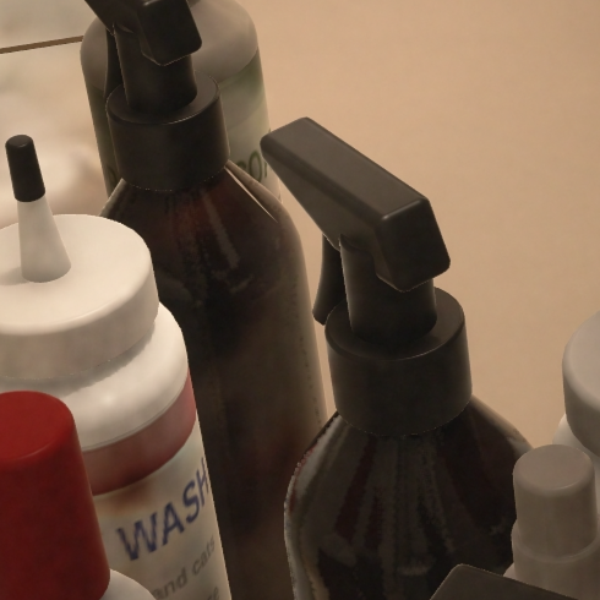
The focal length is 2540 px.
Estimate the camera's range to the spot at (104, 486). Round it. Reply in plain English. Answer: I'd estimate 21 inches.
Camera distance of the spot at (134, 430)? Round it. Reply in plain English. Answer: The spot at (134, 430) sits about 21 inches away.
How far away does the spot at (81, 205) sit from the point where this was shot? Round it. Reply in plain English. Answer: Approximately 32 inches.
Which sits in front relative to the camera, the spot at (14, 299) or the spot at (596, 185)? Reply in plain English. Answer: It looks like the spot at (14, 299) is nearer.
What's the depth of the spot at (208, 295) in this frame? Round it. Reply in plain English. Answer: Around 22 inches.
